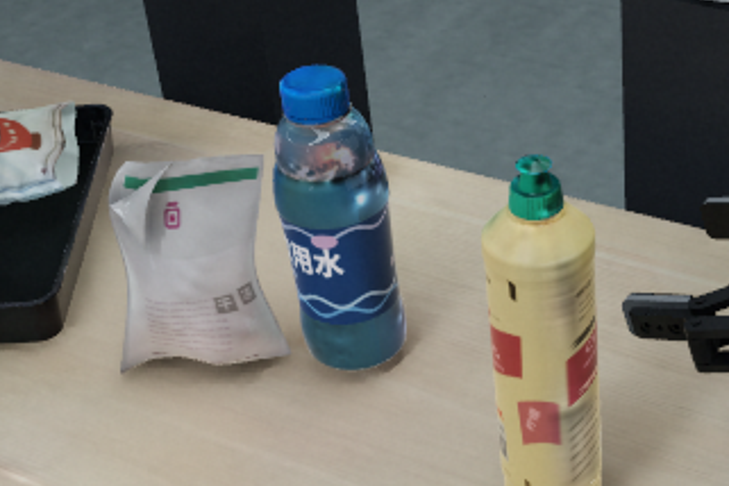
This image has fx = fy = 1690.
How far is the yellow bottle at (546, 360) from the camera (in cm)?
93.5
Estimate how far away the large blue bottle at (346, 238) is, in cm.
106.8
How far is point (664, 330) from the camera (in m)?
0.813
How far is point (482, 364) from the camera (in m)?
1.116
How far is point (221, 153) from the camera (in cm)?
136.8
